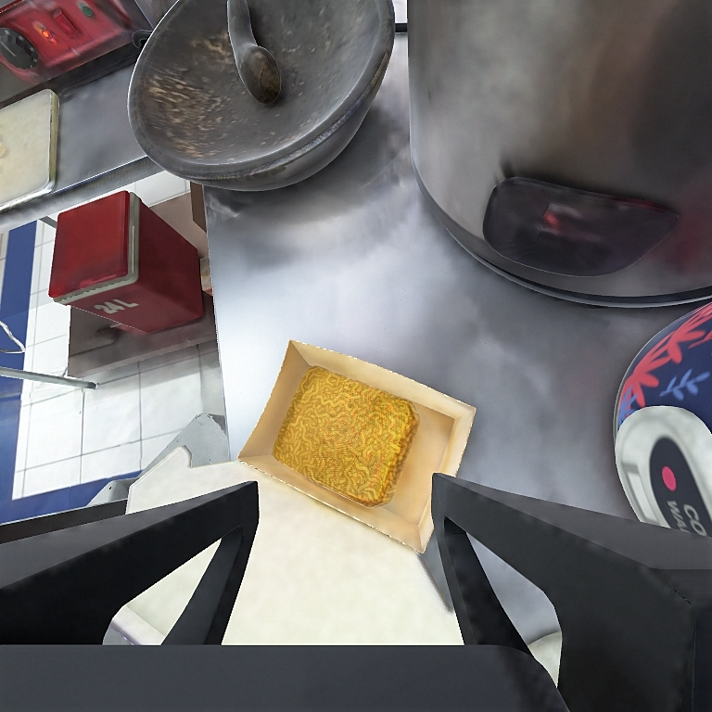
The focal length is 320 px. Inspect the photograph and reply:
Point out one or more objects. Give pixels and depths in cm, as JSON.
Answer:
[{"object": "red cooler box", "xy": [144, 265], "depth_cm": 100.2}, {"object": "stone pestle", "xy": [244, 44], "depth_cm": 40.1}]

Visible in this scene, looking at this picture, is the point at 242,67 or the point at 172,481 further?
the point at 242,67

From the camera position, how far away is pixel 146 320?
1193 mm

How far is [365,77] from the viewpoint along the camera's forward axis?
0.34 meters

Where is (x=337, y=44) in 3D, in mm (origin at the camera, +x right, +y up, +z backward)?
(-23, 392, -404)

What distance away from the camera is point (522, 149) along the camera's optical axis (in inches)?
7.96

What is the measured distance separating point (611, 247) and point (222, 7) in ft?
1.94

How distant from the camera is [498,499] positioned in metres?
0.06

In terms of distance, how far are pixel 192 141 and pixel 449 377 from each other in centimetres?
43.7

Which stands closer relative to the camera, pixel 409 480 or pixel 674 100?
pixel 674 100

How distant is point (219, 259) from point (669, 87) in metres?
0.43

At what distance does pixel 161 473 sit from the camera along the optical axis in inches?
10.82

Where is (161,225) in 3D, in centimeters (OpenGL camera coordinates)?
(-69.3, 46.5, -114.6)

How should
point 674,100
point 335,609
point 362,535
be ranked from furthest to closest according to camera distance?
point 362,535 → point 335,609 → point 674,100

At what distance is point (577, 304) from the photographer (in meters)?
0.32

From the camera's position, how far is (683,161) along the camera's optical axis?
6.41 inches

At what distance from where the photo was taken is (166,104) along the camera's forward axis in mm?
433

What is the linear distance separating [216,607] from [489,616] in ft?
0.20
